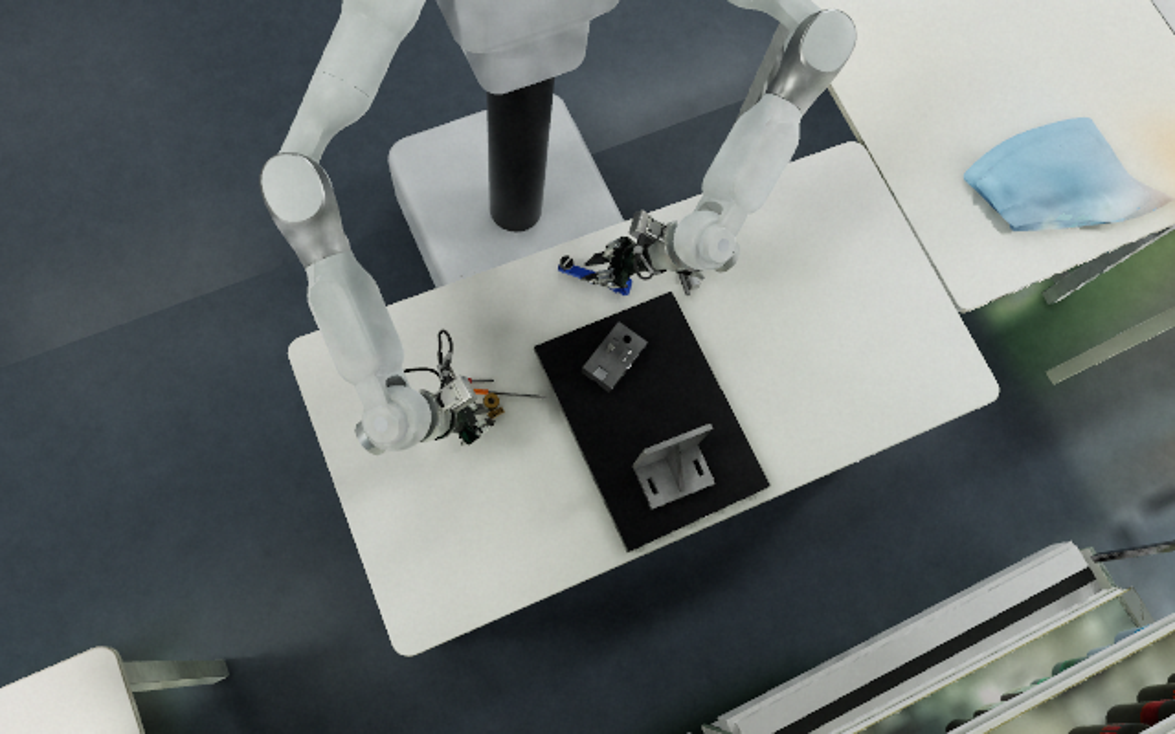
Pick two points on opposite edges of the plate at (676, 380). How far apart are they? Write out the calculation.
Real size: about 39.9 cm
Edges: (604, 317), (698, 519)
Size in the image = sqrt((698 - 604)^2 + (519 - 317)^2) = 223 px
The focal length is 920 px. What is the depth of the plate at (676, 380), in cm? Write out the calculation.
Distance = focal length * real size / size in the image = 920 * 39.9 / 223 = 164.6 cm
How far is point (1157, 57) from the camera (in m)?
2.008
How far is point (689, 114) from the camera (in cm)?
269.1
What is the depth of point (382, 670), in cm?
216.1
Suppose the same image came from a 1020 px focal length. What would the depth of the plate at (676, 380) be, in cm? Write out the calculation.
Distance = focal length * real size / size in the image = 1020 * 39.9 / 223 = 182.5 cm
